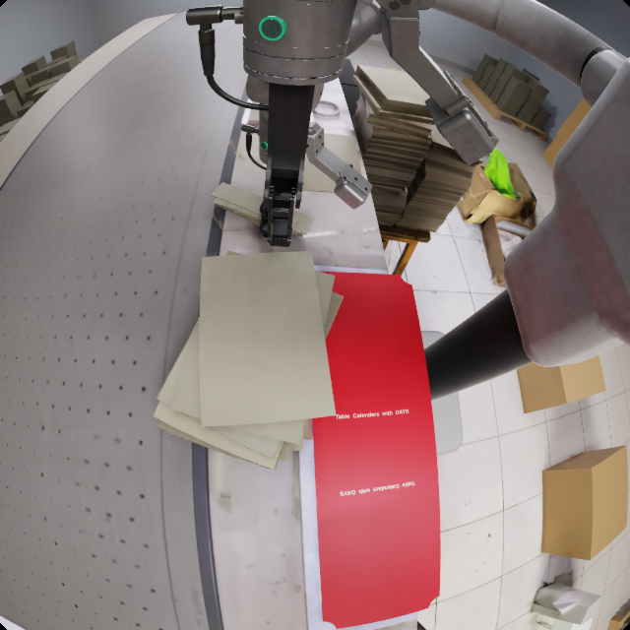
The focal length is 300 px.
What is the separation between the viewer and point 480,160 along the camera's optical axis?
66.0 centimetres

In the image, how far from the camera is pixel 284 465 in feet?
1.250

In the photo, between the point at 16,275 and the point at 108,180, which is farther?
the point at 108,180

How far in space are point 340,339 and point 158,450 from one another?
1.039 feet

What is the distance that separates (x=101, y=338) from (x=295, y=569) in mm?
458

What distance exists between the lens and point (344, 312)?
1.577 feet

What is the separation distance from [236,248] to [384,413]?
36.4cm

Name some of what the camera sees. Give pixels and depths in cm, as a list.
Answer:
- beige panel [258, 379]: 35.0 cm
- carton [589, 495]: 82.2 cm
- green bag [502, 186]: 146.3 cm
- red board [403, 554]: 33.7 cm

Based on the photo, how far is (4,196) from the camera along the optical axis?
1.617 ft

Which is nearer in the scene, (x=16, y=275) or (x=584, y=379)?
(x=16, y=275)

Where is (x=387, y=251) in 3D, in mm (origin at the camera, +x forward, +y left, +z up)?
(1573, -388, 340)

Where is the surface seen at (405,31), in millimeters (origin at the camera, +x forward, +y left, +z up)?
(96, -43, 136)

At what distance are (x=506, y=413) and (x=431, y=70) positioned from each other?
162.2 centimetres

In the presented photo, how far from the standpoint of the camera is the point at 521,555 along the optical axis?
97.1cm

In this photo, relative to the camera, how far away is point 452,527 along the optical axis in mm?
1039

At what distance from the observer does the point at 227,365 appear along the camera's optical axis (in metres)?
0.352

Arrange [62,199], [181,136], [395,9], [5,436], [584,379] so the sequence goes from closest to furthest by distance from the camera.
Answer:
[395,9]
[5,436]
[62,199]
[181,136]
[584,379]

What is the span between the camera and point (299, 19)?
8.9 cm
